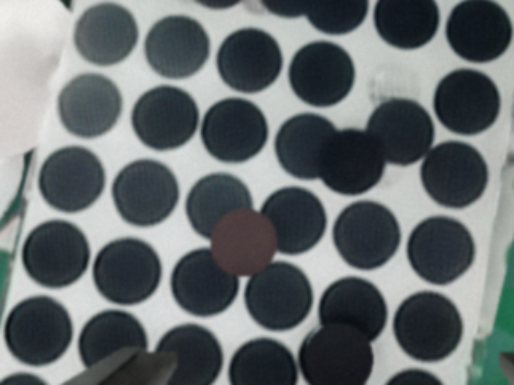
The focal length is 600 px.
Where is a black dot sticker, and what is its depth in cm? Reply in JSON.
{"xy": [351, 355], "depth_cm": 15.3}
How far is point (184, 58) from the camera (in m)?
0.163
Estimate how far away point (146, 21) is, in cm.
16.5
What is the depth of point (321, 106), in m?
0.162
